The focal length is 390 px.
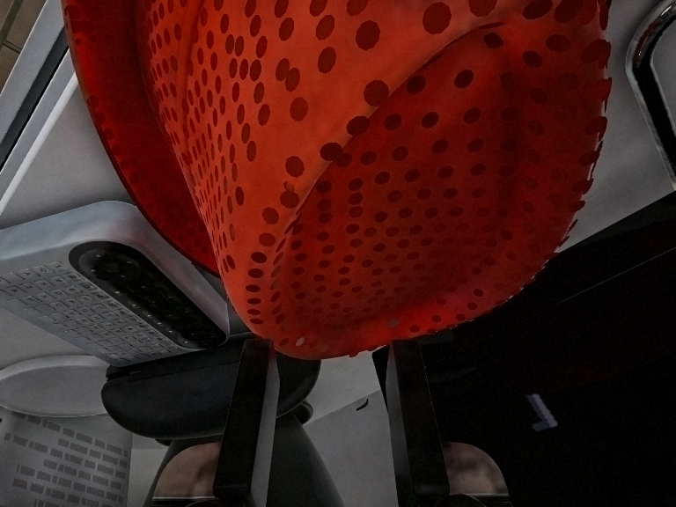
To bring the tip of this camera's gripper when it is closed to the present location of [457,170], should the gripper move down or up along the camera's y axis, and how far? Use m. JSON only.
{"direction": "up", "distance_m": 0.056}

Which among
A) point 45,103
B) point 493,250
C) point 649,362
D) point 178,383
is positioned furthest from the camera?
point 45,103

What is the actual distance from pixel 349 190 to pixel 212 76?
50mm

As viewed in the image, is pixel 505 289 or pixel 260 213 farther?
pixel 505 289

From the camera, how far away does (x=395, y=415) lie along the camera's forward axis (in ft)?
0.31

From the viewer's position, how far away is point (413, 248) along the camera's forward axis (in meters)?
0.15

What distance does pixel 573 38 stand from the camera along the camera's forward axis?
77 millimetres

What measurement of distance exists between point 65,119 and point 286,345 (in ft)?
0.43

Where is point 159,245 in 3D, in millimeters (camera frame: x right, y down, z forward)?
(-94, -4, 207)

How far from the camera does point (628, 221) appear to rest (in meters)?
0.24

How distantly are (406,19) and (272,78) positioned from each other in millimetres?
32

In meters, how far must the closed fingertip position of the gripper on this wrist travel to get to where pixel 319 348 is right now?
0.08

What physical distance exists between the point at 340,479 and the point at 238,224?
66.2 centimetres

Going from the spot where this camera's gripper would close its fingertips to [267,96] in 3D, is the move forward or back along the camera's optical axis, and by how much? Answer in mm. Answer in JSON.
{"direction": "back", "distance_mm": 18}

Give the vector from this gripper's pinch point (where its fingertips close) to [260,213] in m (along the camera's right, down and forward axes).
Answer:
(-0.018, -0.039, -0.009)

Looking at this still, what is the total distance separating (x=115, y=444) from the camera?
0.41 m

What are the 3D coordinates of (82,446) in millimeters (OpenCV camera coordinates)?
(-251, 190, 386)

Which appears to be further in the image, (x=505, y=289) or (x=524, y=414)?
(x=524, y=414)

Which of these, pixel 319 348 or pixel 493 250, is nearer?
pixel 493 250

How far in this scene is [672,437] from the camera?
19.9 centimetres

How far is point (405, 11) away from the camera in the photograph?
0.07m

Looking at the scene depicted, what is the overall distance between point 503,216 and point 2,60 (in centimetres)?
88.3

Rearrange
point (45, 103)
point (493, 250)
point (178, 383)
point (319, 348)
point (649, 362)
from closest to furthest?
point (493, 250)
point (319, 348)
point (649, 362)
point (178, 383)
point (45, 103)

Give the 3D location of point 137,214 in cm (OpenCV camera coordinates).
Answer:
(-10.1, -2.0, 19.8)

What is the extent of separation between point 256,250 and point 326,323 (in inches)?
3.35

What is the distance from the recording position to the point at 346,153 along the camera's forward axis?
111 millimetres

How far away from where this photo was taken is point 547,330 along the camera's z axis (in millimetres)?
252
